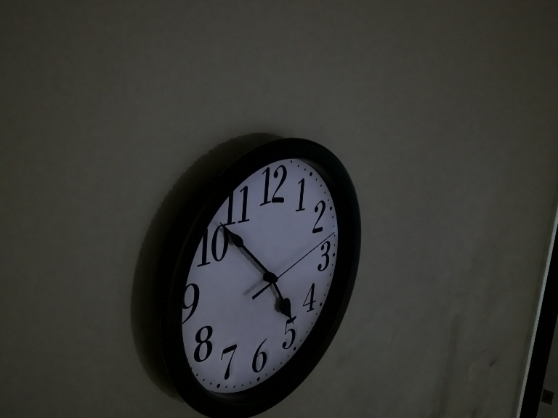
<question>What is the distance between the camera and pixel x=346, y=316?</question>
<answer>25.7 in</answer>
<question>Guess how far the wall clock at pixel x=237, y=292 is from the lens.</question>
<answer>18.4 in</answer>
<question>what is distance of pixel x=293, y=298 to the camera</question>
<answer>20.9 in</answer>
